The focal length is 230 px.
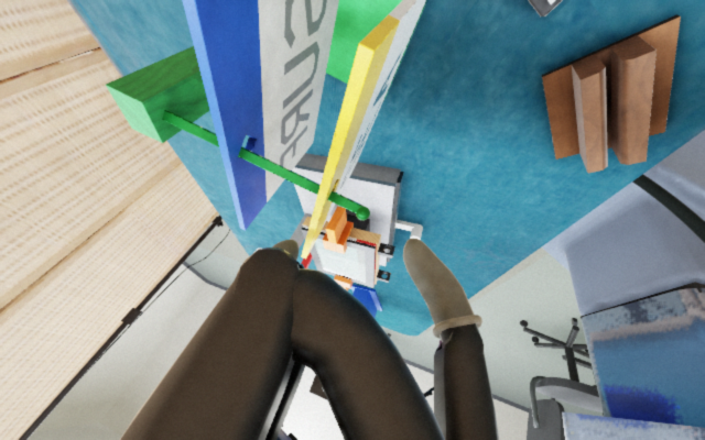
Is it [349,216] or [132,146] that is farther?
[132,146]

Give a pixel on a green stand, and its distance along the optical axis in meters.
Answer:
(172, 96), 0.105 meters

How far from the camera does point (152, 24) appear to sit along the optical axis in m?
0.282

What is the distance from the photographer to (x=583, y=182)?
0.826ft

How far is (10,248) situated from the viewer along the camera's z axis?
670 millimetres

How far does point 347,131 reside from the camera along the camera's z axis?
2.76 inches

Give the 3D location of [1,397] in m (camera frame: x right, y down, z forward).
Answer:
(-1.194, 0.605, 0.781)

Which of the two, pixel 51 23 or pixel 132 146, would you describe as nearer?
pixel 51 23

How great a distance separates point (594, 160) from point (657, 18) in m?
0.095

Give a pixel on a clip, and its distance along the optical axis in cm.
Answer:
[333, 234], 28.3 cm

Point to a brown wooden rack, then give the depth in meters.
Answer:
(617, 111), 0.180 meters

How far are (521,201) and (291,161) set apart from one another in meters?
0.291

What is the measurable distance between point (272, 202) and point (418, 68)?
389mm

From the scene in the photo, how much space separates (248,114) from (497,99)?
0.232 m

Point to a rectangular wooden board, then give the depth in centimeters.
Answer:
(361, 233), 31.2 centimeters

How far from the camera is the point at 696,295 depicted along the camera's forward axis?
0.295 m

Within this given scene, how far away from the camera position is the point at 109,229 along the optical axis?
911mm

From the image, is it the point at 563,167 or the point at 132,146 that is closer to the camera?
the point at 563,167

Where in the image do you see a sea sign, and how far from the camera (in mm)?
[345,136], 72 mm

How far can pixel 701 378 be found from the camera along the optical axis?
10.49 inches

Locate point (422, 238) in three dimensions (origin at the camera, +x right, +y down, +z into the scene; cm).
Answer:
(12.9, 3.4, 42.3)

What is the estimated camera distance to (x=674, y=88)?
0.579 ft
